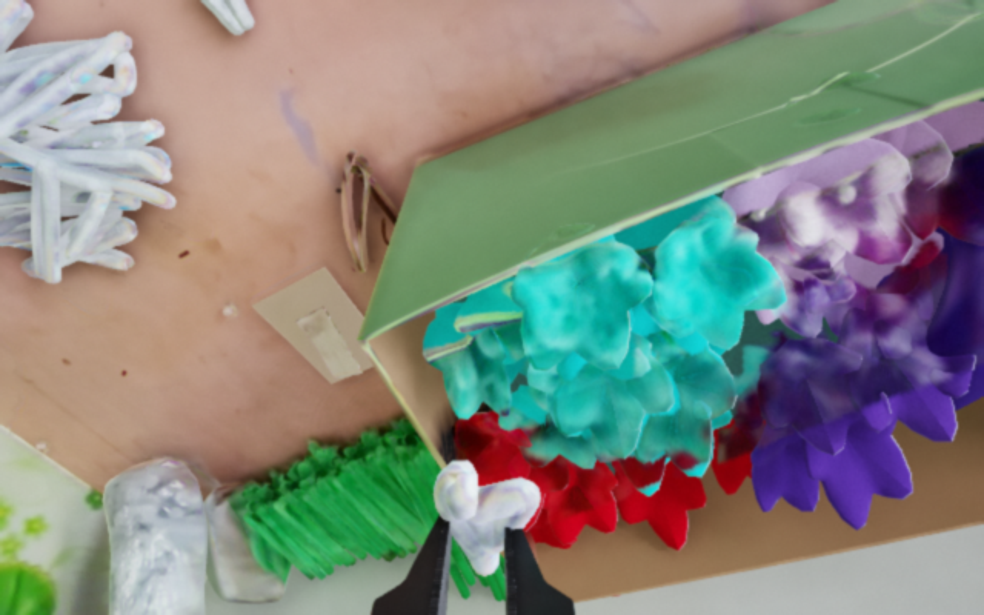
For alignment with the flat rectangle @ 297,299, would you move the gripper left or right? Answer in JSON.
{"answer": "left"}
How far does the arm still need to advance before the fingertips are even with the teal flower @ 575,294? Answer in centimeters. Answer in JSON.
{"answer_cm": 1.5}
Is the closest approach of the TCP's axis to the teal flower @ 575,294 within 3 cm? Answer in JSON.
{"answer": false}
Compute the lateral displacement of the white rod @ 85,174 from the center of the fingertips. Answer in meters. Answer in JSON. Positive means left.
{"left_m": 0.183}
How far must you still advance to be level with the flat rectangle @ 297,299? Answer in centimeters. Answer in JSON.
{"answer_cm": 17.0}
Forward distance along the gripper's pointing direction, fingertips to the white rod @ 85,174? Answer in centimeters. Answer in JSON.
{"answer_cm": 12.9}
